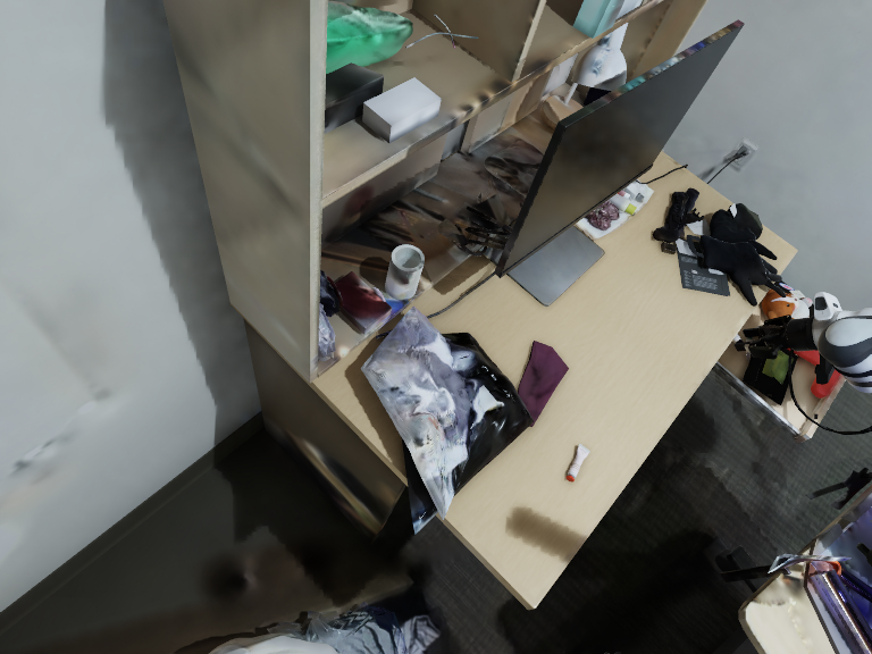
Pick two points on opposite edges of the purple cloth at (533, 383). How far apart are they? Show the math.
Physical size ≈ 7.0 cm
Endpoints: (521, 379), (553, 390)
Size in pixels = √((553 - 521)² + (390 - 379)²) = 34 px
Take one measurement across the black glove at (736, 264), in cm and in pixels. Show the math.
Physical size ≈ 27.7 cm
Endpoints: (676, 249), (780, 276)
Size in pixels = √((780 - 676)² + (276 - 249)²) = 107 px
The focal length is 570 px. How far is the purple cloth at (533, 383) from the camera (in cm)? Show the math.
Depth = focal length · physical size / size in pixels = 570 · 7.0 / 34 = 117.4 cm
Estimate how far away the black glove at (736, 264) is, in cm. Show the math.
Depth = focal length · physical size / size in pixels = 570 · 27.7 / 107 = 147.6 cm
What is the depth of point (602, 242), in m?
1.393
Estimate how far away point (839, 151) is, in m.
1.977
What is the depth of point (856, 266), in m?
2.156
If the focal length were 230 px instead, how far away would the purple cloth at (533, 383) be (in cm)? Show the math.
Depth = focal length · physical size / size in pixels = 230 · 7.0 / 34 = 47.4 cm
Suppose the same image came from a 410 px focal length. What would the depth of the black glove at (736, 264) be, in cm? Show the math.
Depth = focal length · physical size / size in pixels = 410 · 27.7 / 107 = 106.1 cm
